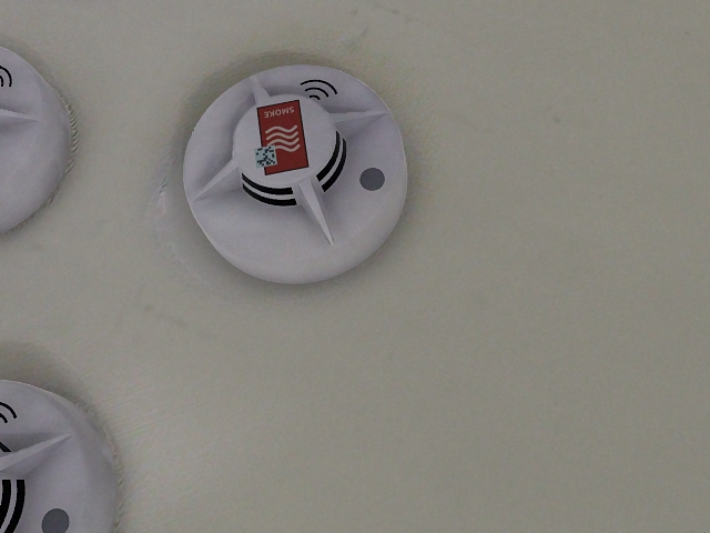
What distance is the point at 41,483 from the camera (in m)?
0.29

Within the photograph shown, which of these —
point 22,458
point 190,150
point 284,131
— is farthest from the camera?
point 190,150

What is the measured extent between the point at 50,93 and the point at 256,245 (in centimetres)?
13.6

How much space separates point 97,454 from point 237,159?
129 millimetres

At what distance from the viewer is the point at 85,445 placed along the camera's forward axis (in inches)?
11.78

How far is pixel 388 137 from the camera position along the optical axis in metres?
0.33

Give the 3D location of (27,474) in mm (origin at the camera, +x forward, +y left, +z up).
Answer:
(293, 123, -78)

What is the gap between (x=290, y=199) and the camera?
315 mm

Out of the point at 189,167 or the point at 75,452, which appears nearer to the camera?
the point at 75,452

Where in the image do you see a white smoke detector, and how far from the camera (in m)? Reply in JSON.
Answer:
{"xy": [283, 190], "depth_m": 0.311}

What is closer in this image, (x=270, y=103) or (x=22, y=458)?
(x=22, y=458)

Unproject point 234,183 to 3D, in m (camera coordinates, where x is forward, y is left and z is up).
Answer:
(0.323, 0.050, 0.034)

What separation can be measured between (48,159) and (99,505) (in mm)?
159

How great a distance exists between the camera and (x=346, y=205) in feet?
1.04

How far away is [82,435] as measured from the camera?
11.85 inches

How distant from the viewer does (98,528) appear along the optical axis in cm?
29.7

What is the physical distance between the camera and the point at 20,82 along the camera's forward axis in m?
0.36
